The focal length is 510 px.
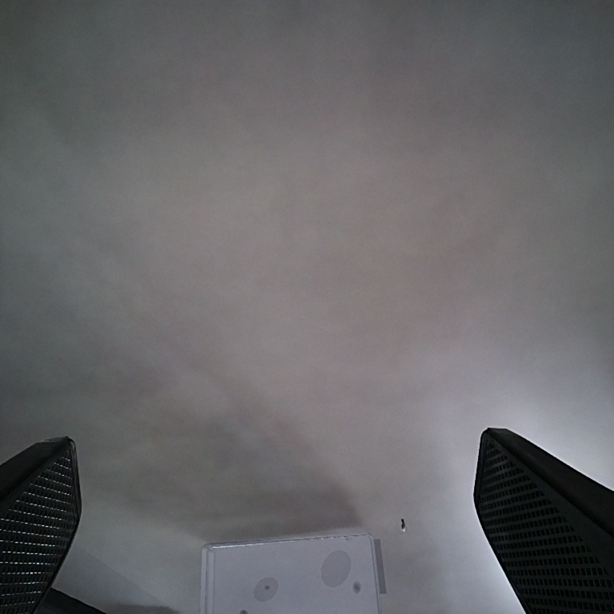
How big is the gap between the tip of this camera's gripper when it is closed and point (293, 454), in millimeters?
125

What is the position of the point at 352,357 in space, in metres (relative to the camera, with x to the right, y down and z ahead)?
(0.018, 0.020, 0.203)

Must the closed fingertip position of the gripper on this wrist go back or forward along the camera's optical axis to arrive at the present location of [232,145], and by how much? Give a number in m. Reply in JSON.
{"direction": "forward", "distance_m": 0.028}

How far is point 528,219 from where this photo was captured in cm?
16.7

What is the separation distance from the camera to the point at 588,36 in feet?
0.438

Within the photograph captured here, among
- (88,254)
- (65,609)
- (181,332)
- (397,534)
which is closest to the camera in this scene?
(88,254)

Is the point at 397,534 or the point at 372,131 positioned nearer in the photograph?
the point at 372,131

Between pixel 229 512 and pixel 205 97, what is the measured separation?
0.214 meters

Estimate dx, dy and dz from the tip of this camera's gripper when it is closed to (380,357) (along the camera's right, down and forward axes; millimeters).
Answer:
(36, -18, 83)

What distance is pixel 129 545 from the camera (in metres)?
0.290

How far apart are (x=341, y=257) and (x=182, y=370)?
0.081 metres

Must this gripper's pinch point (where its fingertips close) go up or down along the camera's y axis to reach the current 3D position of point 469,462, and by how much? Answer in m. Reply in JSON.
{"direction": "down", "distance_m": 0.038}

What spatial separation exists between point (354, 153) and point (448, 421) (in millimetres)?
135

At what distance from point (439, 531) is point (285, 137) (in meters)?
0.242

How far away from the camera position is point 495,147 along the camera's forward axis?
151 millimetres

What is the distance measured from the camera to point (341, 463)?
247 mm

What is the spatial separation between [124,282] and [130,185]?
37 millimetres

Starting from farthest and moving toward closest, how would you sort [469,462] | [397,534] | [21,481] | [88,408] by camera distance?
[397,534]
[469,462]
[88,408]
[21,481]

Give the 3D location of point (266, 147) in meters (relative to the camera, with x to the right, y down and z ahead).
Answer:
(-0.012, -0.047, 0.149)

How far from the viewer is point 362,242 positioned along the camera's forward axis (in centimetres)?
17.0

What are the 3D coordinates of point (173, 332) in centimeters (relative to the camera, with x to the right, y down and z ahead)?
(-5.0, 1.0, 19.2)

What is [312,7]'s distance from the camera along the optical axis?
0.418 feet

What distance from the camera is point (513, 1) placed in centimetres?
12.8

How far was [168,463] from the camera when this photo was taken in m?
0.243

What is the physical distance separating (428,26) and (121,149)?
9.1 cm

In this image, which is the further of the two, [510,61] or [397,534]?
[397,534]

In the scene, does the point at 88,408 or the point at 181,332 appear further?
the point at 88,408
